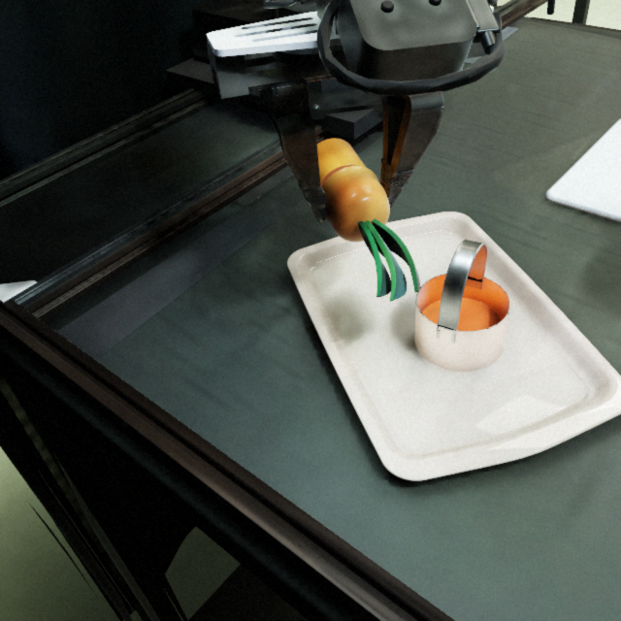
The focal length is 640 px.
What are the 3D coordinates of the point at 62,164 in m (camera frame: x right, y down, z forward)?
(-0.239, -0.141, 0.615)

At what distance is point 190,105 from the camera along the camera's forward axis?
2.340ft

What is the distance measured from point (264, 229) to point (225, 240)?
3.3 cm

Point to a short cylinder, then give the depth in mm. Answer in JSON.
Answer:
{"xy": [478, 351], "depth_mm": 379}

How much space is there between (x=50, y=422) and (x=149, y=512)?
423mm

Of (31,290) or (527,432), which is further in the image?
(31,290)

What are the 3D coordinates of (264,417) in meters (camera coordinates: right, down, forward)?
(-0.028, 0.064, 0.381)

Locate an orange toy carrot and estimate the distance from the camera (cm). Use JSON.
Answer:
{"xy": [357, 185], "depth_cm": 38.7}

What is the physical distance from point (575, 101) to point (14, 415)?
0.698m

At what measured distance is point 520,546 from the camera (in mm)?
308

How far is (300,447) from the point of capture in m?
0.362

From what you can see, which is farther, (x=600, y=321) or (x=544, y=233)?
(x=544, y=233)

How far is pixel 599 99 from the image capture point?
655 millimetres

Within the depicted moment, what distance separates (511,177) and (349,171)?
223 mm

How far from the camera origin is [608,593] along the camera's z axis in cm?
28.8

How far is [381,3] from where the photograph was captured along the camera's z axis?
0.251 metres

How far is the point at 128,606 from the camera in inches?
41.21

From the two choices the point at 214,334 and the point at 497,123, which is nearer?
the point at 214,334

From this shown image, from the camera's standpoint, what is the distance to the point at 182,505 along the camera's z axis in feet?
1.154
